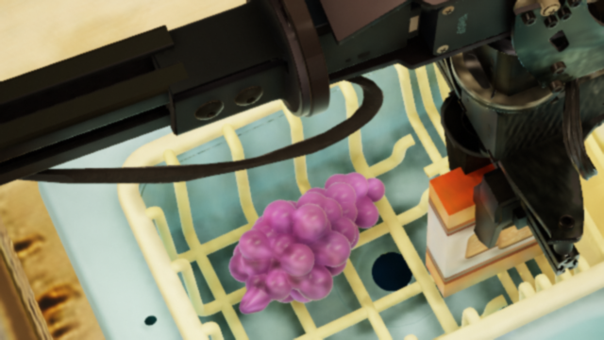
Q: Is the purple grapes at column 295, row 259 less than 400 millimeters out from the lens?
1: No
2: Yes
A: 1
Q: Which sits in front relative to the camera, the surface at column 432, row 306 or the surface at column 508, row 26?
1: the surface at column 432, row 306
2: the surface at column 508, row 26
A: 2
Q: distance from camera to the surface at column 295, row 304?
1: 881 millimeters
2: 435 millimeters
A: 1
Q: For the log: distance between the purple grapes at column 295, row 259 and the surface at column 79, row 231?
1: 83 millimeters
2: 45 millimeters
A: 1
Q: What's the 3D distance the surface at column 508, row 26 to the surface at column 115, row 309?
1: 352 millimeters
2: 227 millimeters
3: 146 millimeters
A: 2
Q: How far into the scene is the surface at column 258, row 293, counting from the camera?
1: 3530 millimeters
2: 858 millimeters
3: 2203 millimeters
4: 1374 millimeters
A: 2
